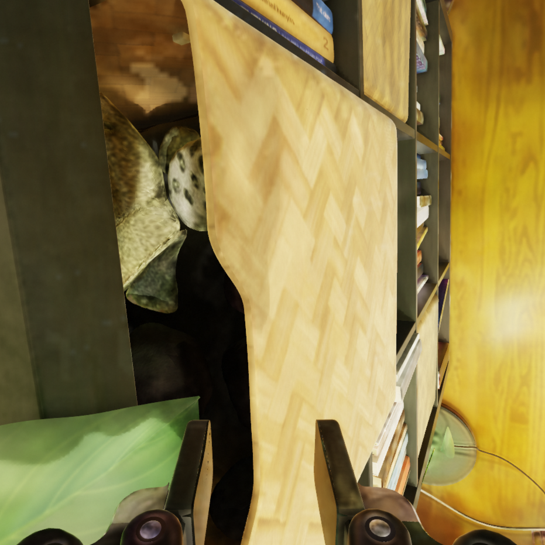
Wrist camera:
the spot at column 256, row 300 offset from the jaw tips along pointing direction (millimeters):
43
the spot at column 215, row 357 horizontal side vs hand:
left
the spot at column 256, row 300 offset from gripper (L/R) (millimeters; positive means right):
-2
hand-cam up/down offset from the tool axis to the spot at column 256, row 300 (millimeters; use signs: + is up):
35
sideways alignment to the spot at column 295, row 407 (millimeters; use signs: + is right):
18
approach-axis distance from the gripper tips to the spot at column 215, row 357 (millimeters):
182
